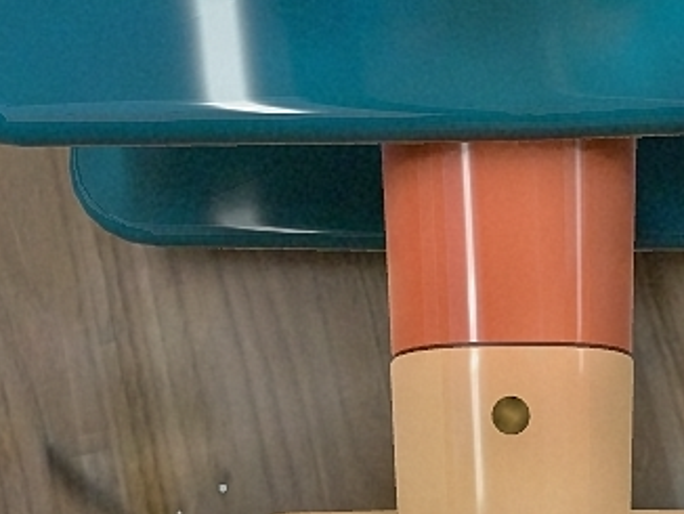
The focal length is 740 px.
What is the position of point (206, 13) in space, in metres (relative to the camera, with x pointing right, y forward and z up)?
(-0.025, 0.144, 0.046)

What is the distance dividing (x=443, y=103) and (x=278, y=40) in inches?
1.32

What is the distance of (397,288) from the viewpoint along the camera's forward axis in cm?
14.4

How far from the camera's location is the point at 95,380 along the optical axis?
240mm

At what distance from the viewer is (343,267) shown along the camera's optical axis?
0.231 m

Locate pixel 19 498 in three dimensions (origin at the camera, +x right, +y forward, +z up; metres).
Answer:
(-0.097, 0.240, -0.074)

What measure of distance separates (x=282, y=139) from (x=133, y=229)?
8.5cm

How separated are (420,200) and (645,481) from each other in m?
0.126

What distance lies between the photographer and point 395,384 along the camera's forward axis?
0.468 ft

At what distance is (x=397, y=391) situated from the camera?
0.141 metres

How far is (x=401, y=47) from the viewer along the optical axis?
0.135 meters

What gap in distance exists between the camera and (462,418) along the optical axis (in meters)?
0.127

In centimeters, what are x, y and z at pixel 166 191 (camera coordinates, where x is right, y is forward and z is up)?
(-4.7, 21.3, 1.8)

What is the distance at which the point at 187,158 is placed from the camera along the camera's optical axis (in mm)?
216

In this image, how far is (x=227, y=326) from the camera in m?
0.235

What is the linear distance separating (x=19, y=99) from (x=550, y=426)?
0.373 ft
